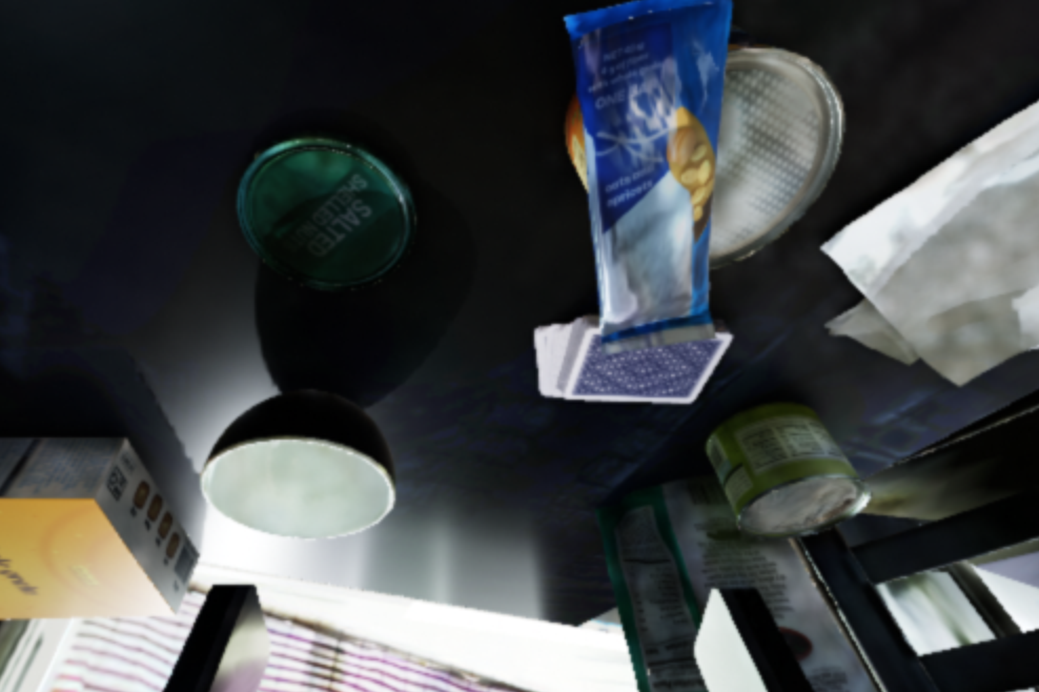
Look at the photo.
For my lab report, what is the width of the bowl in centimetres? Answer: ~10 cm
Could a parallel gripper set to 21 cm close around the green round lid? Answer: Yes
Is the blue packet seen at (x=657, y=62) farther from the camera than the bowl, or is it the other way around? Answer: The bowl
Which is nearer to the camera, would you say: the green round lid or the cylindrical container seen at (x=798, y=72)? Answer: The cylindrical container
